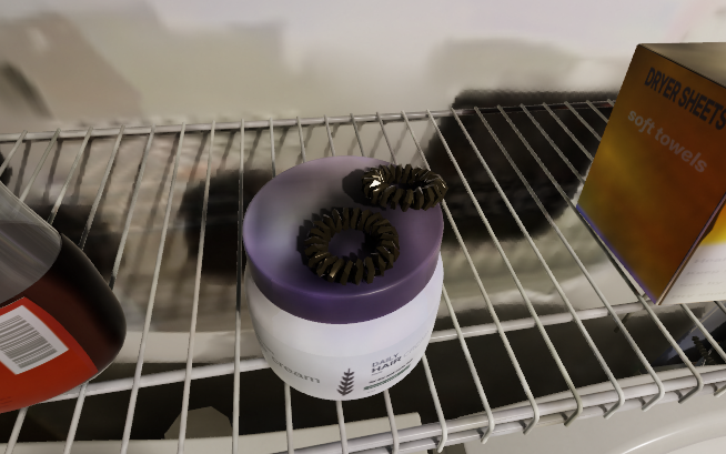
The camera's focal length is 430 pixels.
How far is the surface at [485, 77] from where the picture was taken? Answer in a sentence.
The z-distance from the camera to the surface at [485, 77] is 445 mm.

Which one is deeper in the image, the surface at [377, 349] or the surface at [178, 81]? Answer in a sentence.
Of the surface at [178, 81] and the surface at [377, 349], the camera is farther from the surface at [178, 81].

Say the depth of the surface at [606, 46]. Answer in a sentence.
The surface at [606, 46] lies at roughly 443 mm from the camera.

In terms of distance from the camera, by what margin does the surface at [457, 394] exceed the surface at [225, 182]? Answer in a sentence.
The surface at [457, 394] is farther from the camera than the surface at [225, 182] by 587 mm.

